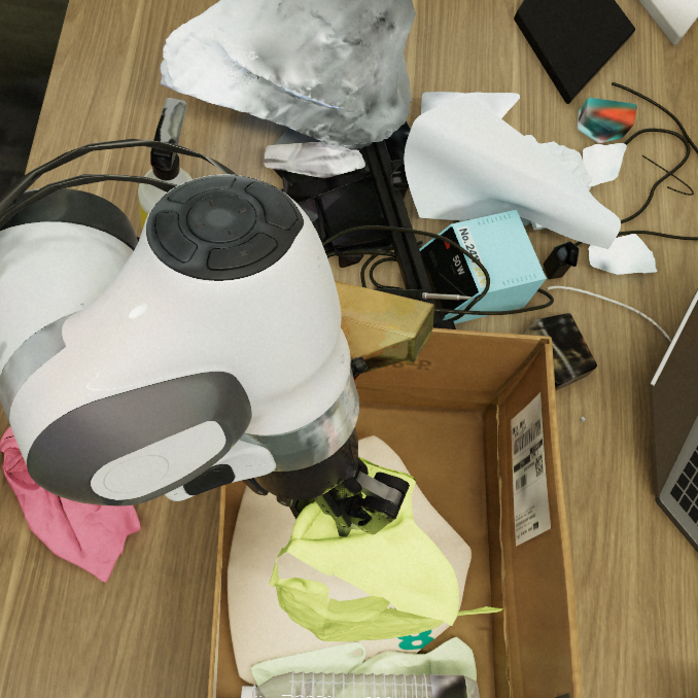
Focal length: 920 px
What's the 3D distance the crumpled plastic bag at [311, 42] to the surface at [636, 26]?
0.688 m.

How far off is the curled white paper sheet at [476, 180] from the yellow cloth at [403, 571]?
0.707 m.

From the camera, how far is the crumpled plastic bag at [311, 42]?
1.173 m.

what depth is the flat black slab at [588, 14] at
1.552 m.

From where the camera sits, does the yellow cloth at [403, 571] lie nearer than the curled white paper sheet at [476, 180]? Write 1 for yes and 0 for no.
1

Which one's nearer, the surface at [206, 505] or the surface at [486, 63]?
The surface at [206, 505].

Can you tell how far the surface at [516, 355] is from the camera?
1.078 m.

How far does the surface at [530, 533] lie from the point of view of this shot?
1.033 m.

